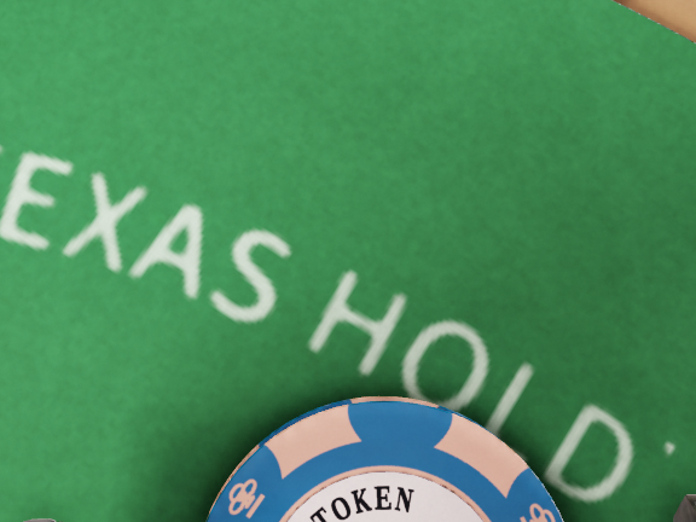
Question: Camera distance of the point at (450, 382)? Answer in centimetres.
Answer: Approximately 11.1 centimetres.

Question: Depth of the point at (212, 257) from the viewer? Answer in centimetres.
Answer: It's 11.4 centimetres away.

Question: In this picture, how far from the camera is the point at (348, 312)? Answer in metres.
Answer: About 0.112 metres.

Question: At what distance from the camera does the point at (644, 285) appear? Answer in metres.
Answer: 0.112 metres from the camera.

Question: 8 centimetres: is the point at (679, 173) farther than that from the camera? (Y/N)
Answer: Y

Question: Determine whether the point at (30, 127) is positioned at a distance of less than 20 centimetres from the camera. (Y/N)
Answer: Y

